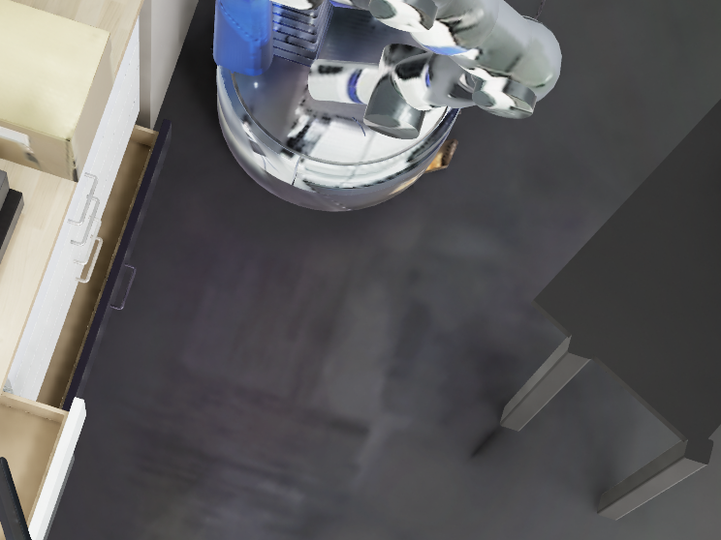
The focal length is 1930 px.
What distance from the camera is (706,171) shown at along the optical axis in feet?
12.772

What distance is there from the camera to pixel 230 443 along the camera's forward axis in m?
4.394

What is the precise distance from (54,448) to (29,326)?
0.252m

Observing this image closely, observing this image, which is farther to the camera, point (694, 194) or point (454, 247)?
point (454, 247)

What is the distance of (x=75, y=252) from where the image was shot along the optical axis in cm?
396.8

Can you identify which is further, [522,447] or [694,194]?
[522,447]

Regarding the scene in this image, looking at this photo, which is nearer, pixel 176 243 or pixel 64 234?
pixel 64 234

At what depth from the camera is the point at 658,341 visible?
3.786 meters

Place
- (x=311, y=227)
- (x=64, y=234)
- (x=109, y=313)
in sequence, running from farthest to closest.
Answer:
(x=311, y=227)
(x=109, y=313)
(x=64, y=234)

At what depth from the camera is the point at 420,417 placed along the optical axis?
14.626 feet

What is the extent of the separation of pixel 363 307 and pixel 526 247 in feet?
1.377

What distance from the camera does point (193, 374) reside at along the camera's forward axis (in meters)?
4.428

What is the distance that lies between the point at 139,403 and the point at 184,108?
0.723m

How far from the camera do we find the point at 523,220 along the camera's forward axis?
15.140 feet

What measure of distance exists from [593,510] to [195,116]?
4.310ft

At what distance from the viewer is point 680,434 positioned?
12.291ft

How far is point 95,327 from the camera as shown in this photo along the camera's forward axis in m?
4.170

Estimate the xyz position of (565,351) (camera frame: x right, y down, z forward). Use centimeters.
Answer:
(40.0, 16.0, 378.2)

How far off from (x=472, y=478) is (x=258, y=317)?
616 millimetres

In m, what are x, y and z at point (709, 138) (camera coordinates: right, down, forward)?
(0.704, -0.265, 3.913)

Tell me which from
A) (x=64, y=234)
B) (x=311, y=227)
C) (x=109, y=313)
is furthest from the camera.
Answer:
(x=311, y=227)

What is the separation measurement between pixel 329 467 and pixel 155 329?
1.676ft

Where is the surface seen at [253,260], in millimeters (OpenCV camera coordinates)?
(-250, -22, 4516)
